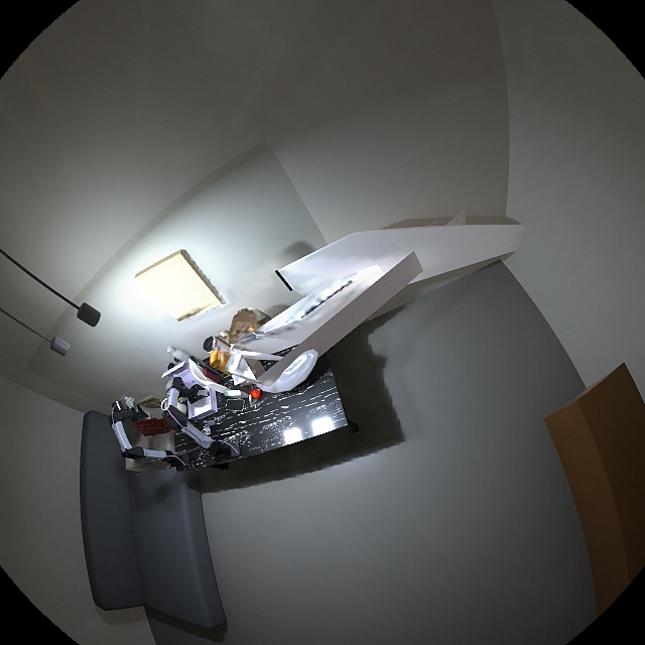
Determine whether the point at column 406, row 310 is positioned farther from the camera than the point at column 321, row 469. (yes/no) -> Yes.
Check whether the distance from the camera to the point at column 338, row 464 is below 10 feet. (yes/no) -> Yes.
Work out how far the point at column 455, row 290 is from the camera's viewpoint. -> Around 6.3 feet.
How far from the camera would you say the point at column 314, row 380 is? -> About 5.0 feet.
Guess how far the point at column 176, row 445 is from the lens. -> Roughly 5.5 feet.
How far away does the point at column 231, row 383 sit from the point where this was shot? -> Roughly 5.8 feet.
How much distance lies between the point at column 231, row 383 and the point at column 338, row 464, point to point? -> Roughly 2.9 feet.
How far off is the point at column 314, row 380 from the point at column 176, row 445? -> Roughly 3.8 feet in a straight line.
